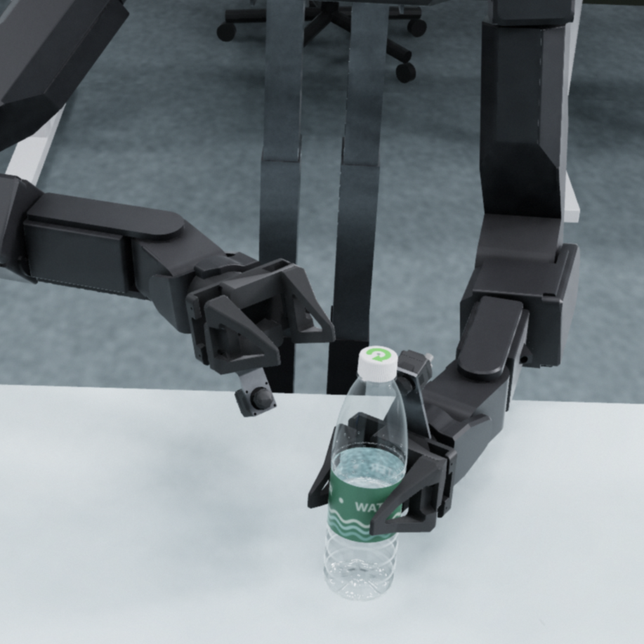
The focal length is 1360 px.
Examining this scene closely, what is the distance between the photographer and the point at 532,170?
1436 millimetres

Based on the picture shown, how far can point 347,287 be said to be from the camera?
168.1 cm

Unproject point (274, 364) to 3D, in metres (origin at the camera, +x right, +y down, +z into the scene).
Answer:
(-0.038, 0.035, 1.100)

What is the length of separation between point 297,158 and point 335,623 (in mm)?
623

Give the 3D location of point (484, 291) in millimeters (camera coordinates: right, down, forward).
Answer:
(167, -31, 1395)

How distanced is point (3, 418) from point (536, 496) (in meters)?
0.53

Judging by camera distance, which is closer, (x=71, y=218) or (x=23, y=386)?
(x=71, y=218)

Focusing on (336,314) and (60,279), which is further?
(336,314)

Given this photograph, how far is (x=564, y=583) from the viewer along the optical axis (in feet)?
3.96

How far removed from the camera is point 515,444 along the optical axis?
1371 millimetres

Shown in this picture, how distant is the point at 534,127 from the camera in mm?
1394

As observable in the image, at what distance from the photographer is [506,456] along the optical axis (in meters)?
1.35

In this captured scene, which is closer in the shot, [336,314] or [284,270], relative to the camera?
[284,270]

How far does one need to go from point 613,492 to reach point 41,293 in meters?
1.81

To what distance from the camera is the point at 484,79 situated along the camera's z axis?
1405 millimetres

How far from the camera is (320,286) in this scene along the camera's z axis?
9.684ft

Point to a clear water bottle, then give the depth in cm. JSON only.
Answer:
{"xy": [347, 561], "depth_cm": 114.8}

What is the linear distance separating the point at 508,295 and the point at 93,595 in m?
0.51
